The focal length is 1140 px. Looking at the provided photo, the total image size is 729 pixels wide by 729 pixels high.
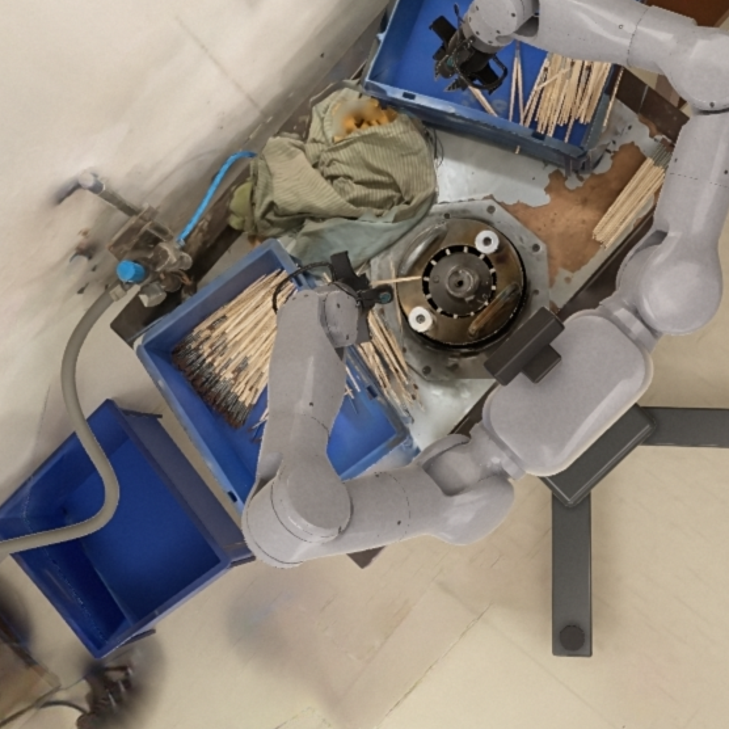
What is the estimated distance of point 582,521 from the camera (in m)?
2.609

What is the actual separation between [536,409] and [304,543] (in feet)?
1.209

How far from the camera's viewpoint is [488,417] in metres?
1.523

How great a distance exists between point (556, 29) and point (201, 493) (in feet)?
5.302

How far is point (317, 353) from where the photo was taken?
1474mm

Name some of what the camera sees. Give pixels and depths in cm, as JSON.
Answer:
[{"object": "grey green plain cloth", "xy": [357, 241], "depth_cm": 203.2}, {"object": "blue crate", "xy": [203, 429], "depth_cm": 199.1}, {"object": "paintbrushes", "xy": [258, 327], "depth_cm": 202.8}, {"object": "olive striped cloth", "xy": [361, 135], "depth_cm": 201.6}]

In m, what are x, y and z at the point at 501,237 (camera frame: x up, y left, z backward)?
(0.219, -0.237, -1.971)

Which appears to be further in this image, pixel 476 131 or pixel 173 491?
pixel 173 491

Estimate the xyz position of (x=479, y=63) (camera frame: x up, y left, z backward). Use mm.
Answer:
(456, -174, -1725)

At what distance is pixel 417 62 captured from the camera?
205.3 centimetres

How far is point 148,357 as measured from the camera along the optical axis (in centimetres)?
198.2

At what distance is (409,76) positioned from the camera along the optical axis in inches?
80.88

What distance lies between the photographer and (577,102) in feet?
6.439

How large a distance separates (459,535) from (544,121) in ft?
2.664

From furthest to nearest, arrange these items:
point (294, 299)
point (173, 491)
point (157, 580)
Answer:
point (157, 580), point (173, 491), point (294, 299)

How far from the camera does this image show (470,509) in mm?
1496

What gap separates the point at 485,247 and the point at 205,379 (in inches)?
22.02

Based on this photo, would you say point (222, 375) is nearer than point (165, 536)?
Yes
